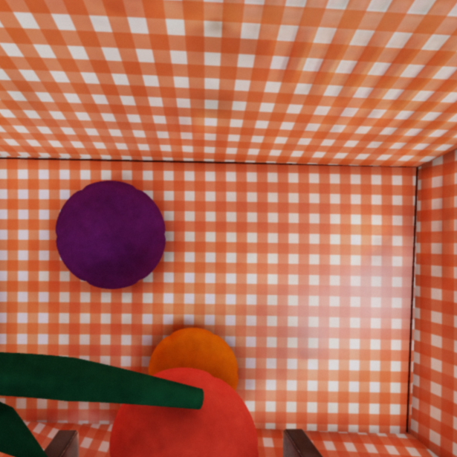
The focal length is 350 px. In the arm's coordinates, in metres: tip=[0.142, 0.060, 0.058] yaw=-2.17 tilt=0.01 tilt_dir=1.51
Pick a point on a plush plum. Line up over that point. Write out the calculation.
Plush plum: pixel (110, 235)
Spot straight below the gripper: (182, 425)
Gap right in the picture ≈ -0.029 m
Gap up in the picture ≈ 0.081 m
Picture right, in the arm's axes = (cos(yaw), sin(yaw)) = (cos(-2.17), sin(-2.17)) = (-0.564, -0.826)
Picture up, in the arm's axes = (-sin(yaw), cos(yaw)) = (0.826, -0.564)
Move = gap right × picture right + gap up × picture up = -0.029 × (-0.564, -0.826) + 0.081 × (0.826, -0.564) = (0.083, -0.022) m
New position = tip + move = (0.142, 0.060) + (0.083, -0.022) = (0.225, 0.038) m
Length of the move = √(0.083² + (-0.022)²) = 0.086 m
Lined up to begin with (within 0.02 m)? 0.086 ≥ 0.02, so no
